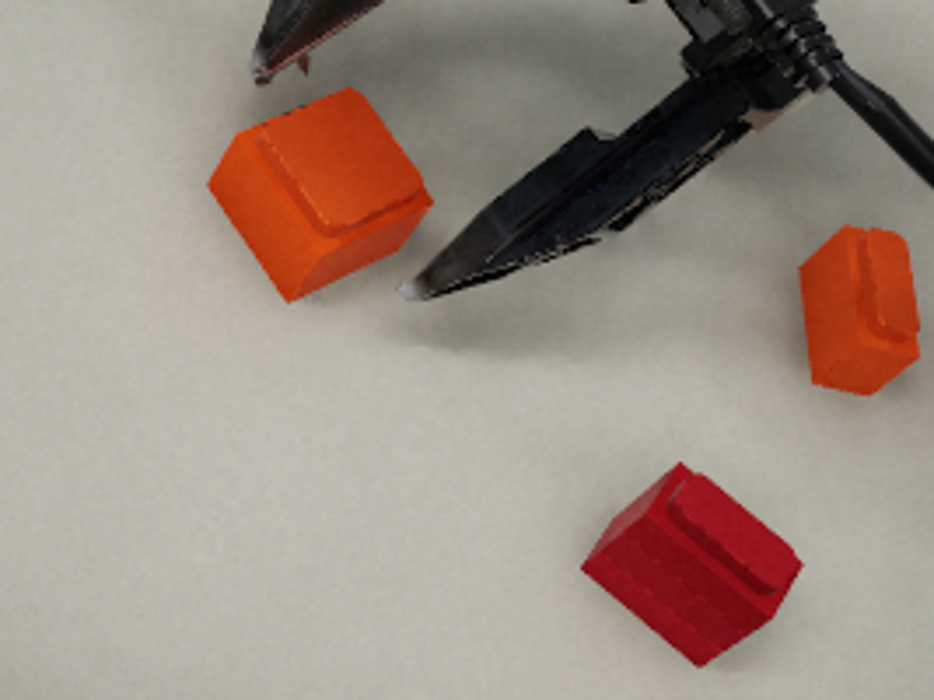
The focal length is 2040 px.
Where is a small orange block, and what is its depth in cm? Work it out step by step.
Location: (865, 299)
Edge pixels: (851, 227), (870, 395)
Apparent size = √((870 − 851)² + (395 − 227)²) = 169 px
Actual size ≈ 3.8 cm
Distance = focal length × actual size / apparent size = 2040 × 3.8 / 169 = 45.9 cm
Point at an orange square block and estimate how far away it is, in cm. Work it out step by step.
Location: (355, 204)
Edge pixels: (245, 239), (395, 140)
Apparent size = √((395 − 245)² + (239 − 140)²) = 180 px
Actual size ≈ 3.7 cm
Distance = focal length × actual size / apparent size = 2040 × 3.7 / 180 = 41.9 cm
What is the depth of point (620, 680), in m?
0.401
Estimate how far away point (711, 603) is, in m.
0.394
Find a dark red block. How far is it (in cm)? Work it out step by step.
Location: (736, 579)
Edge pixels: (625, 507), (765, 624)
Apparent size = √((765 − 625)² + (624 − 507)²) = 182 px
Actual size ≈ 3.5 cm
Distance = focal length × actual size / apparent size = 2040 × 3.5 / 182 = 39.2 cm
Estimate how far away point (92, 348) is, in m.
0.396
